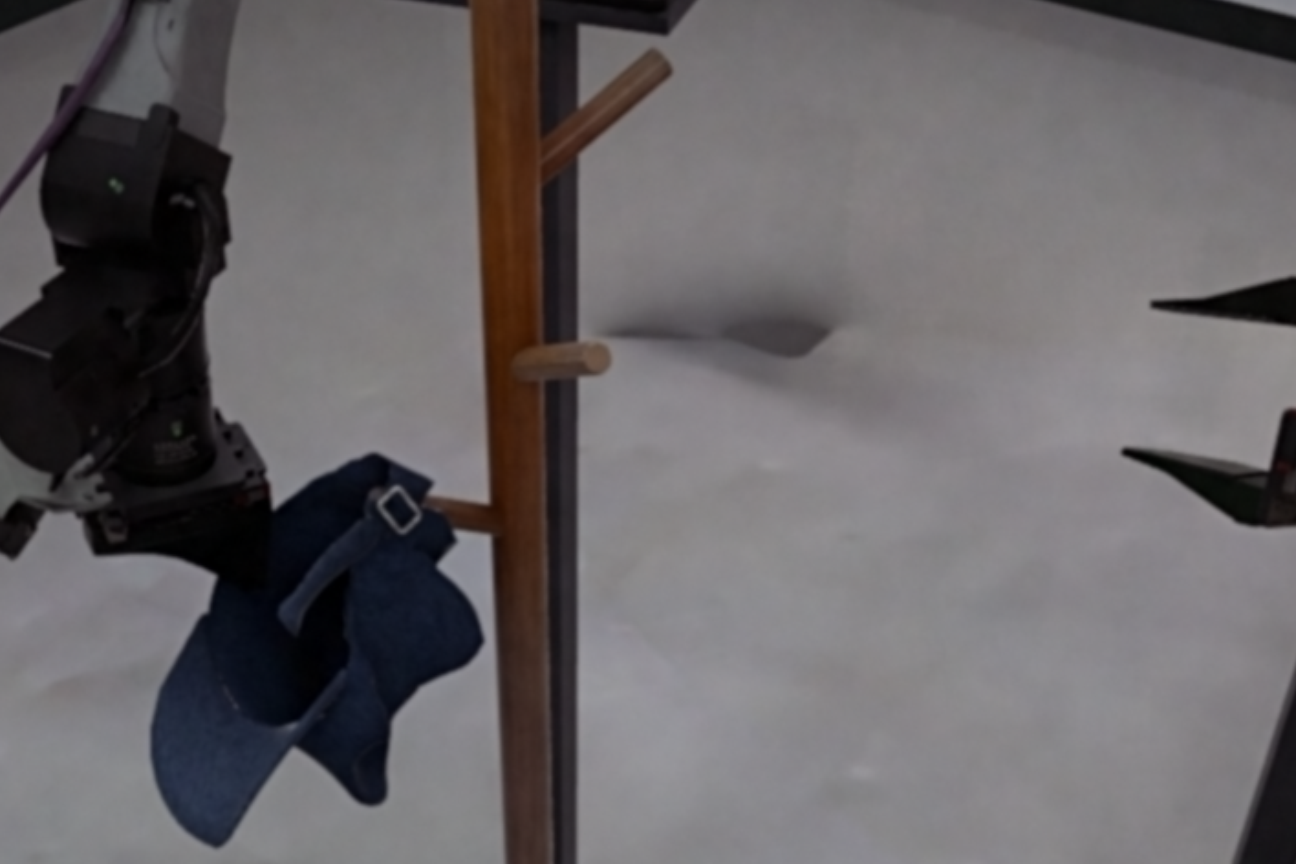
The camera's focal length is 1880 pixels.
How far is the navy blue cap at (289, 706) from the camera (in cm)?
103.4
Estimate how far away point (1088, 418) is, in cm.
259.2
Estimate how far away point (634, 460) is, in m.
2.524
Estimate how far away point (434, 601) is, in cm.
102.8
